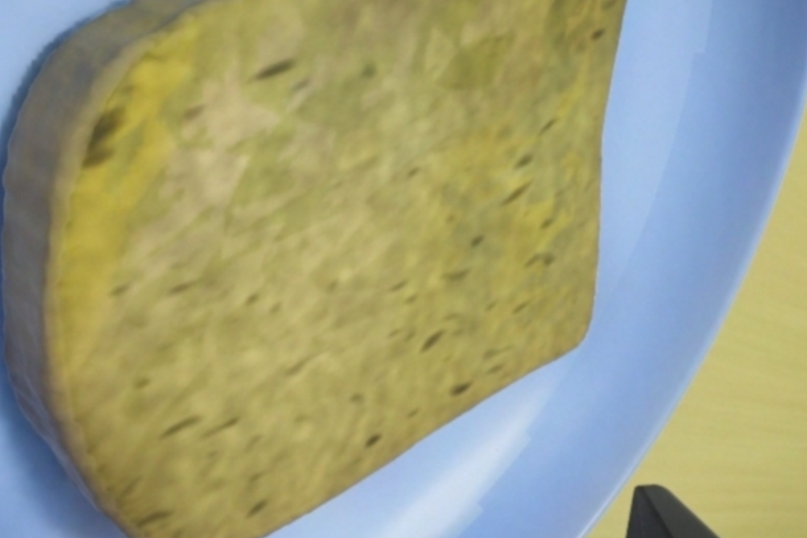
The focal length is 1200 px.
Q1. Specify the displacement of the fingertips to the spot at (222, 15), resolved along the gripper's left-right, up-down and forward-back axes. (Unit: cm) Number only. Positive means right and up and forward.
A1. (-1.0, +3.6, +5.2)

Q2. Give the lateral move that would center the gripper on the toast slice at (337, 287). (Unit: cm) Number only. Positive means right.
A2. +0.4

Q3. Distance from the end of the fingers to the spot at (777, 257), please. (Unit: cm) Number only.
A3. 26.3

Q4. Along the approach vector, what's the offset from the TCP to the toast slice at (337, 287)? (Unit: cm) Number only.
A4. 6.6

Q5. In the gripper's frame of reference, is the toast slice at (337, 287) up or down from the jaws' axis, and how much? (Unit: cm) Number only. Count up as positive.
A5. -1.6

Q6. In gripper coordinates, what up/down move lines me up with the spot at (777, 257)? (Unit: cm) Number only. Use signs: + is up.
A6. -10.2

